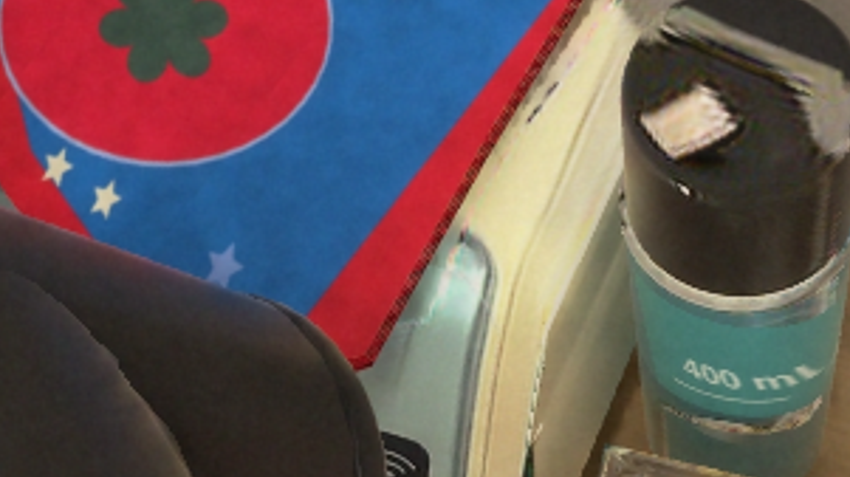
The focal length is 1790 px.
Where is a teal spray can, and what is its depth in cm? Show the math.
Pixel: (732, 359)
Endpoints: (635, 329), (840, 334)
Apparent size = √((840 − 635)² + (334 − 329)²) = 205 px
Actual size ≈ 5.5 cm
Depth = focal length × actual size / apparent size = 1790 × 5.5 / 205 = 48.0 cm
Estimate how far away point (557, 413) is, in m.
0.47
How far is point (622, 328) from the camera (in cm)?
52.0
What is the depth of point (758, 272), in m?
0.41
